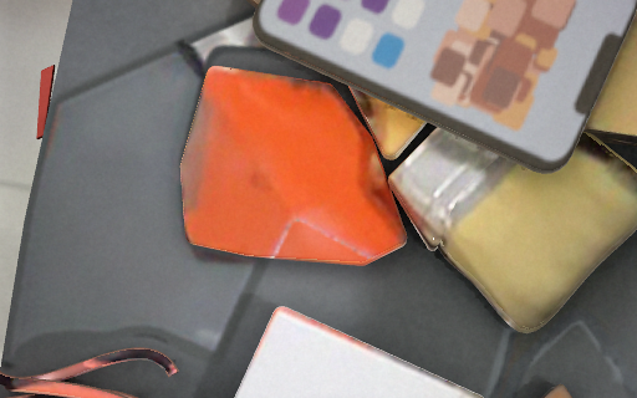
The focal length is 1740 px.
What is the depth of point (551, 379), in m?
0.70
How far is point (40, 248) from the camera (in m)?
0.72
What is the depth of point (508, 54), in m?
0.69
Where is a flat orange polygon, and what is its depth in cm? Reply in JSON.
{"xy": [269, 148], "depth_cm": 71.4}
